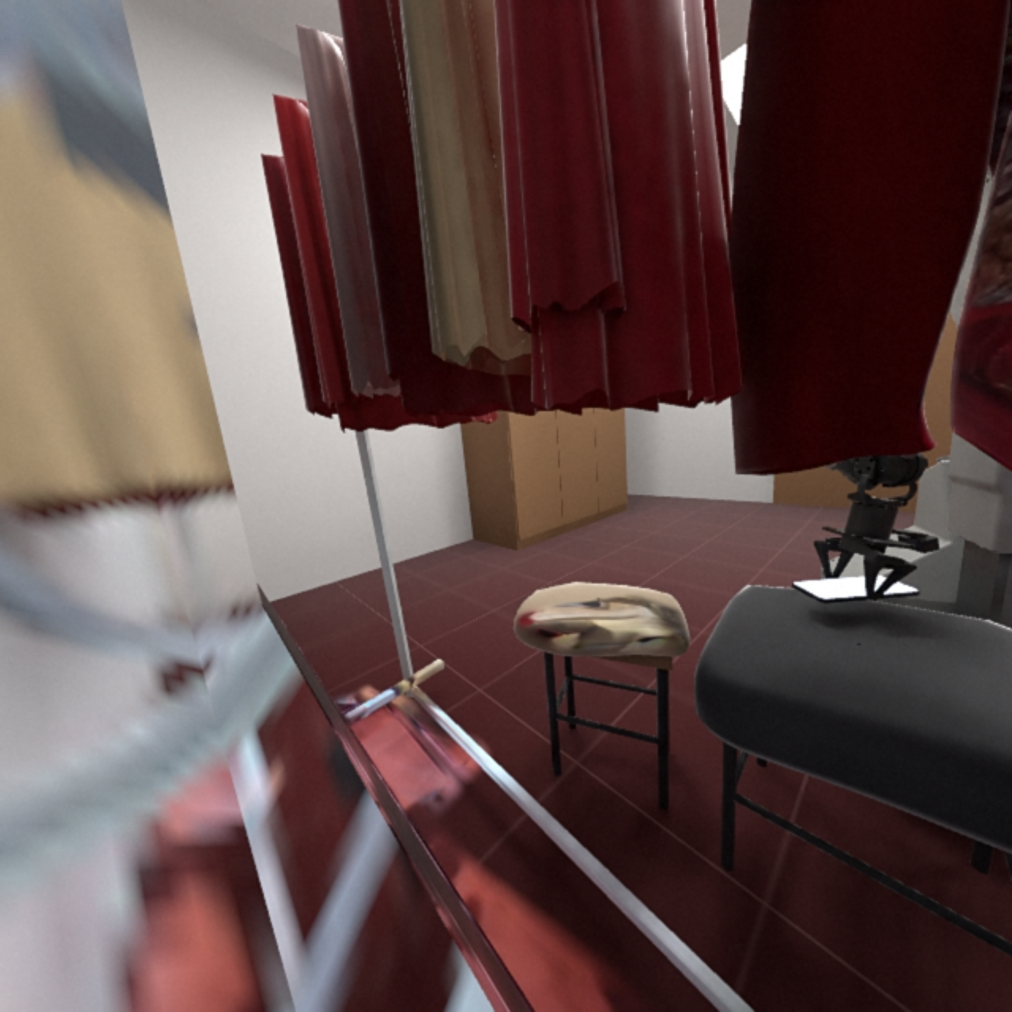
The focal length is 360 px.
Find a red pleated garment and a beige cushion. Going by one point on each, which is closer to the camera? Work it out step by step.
Red pleated garment: at (645, 81), depth ≈ 29.3 cm
Beige cushion: at (571, 609), depth ≈ 77.9 cm
Compare the depths: 29.3 < 77.9
Closer: red pleated garment
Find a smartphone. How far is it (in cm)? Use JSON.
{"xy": [838, 593], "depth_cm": 62.3}
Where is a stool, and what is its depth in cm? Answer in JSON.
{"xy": [661, 696], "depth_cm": 73.4}
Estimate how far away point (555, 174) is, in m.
0.248
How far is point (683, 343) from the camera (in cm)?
32.6
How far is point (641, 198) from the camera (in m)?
0.293
